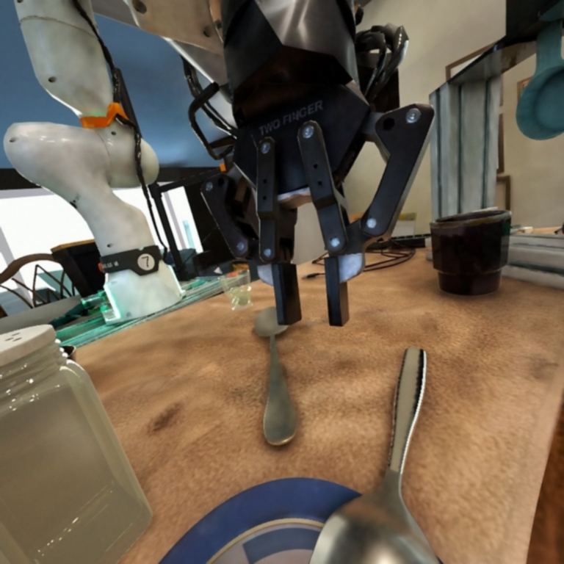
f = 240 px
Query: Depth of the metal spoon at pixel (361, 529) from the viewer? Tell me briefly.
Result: Depth: 7.2 cm.
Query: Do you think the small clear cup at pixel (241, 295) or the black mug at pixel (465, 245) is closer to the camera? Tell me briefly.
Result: That would be the black mug.
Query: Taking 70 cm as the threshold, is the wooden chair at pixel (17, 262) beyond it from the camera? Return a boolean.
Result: true
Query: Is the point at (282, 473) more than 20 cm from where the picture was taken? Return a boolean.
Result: false
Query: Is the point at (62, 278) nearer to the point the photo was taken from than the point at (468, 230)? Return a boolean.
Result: false
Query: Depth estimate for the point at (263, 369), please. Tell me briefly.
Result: Approximately 22.3 cm.
